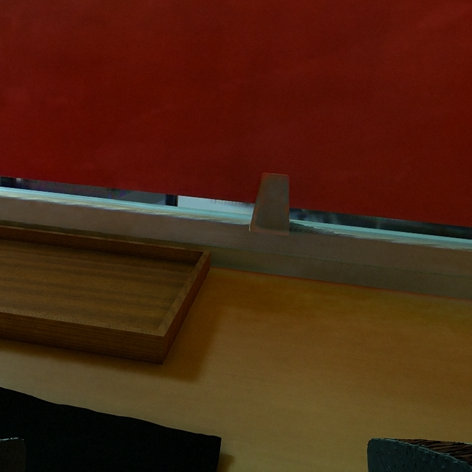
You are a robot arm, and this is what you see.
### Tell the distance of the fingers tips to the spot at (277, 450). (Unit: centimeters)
About 17.7 cm

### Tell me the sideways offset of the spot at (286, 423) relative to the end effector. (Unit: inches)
2.4 in right

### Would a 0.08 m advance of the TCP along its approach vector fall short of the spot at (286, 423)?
Yes

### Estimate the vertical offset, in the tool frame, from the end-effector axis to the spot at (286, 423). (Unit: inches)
1.6 in down

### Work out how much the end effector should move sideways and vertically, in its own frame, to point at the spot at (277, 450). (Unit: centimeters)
5.0 cm right / 5.0 cm down

